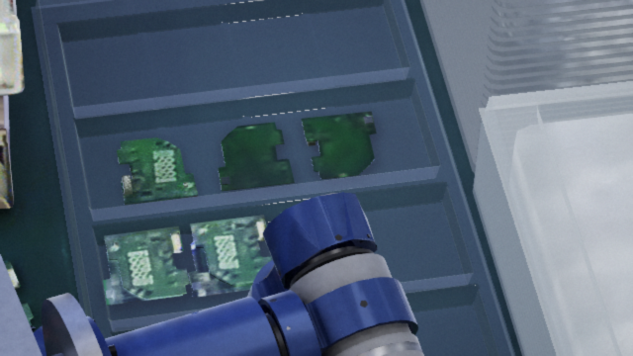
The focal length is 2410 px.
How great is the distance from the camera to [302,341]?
163.1 cm

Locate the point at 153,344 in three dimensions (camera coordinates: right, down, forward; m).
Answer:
(-0.109, 0.111, 1.613)

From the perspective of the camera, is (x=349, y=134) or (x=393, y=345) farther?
(x=349, y=134)

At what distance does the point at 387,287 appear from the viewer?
1.658m

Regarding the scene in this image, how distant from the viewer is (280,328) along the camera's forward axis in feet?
5.365

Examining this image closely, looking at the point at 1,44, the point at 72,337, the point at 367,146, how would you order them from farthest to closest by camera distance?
1. the point at 367,146
2. the point at 1,44
3. the point at 72,337

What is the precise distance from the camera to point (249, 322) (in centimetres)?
162.7

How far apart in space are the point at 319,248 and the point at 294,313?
0.053m

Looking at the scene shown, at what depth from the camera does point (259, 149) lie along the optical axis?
2.323 meters

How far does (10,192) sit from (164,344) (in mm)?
669

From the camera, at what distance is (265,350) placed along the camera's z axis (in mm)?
1620

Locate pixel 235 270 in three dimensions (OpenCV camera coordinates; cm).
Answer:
(-7.4, 8.5, 221.9)

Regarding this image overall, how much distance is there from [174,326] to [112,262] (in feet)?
1.981

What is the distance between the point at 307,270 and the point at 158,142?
2.246ft

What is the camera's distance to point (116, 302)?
7.193ft

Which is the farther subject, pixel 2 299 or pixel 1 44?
pixel 1 44

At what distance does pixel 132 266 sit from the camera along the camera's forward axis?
221.9 cm
